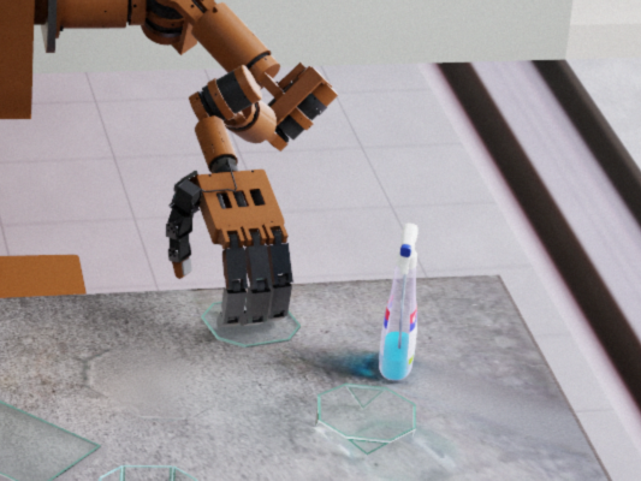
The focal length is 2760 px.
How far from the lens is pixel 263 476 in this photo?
4085mm

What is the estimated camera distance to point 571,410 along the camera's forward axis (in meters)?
4.311

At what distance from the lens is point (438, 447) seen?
418.8cm

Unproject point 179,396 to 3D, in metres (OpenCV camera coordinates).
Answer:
(-0.217, 0.241, 4.263)

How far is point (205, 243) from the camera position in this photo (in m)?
6.309

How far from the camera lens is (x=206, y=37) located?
4878 millimetres

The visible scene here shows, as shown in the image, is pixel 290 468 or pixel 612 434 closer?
pixel 290 468

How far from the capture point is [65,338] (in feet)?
14.399

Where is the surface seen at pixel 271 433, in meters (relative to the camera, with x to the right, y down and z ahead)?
(-0.075, 0.293, 4.189)

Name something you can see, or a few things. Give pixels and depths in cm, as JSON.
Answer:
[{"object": "spray bottle", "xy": [397, 309], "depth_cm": 429.7}, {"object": "clear octagonal glass stand", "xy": [381, 409], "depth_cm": 420.3}]

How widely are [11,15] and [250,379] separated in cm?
93.0

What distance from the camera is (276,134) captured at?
15.799 ft

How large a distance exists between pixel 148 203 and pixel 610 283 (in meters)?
1.092

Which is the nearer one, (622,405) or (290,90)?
(290,90)

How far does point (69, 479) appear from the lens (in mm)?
4041

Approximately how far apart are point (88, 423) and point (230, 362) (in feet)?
0.958

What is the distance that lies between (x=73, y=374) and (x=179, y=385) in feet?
0.544

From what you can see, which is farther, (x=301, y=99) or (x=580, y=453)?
(x=301, y=99)
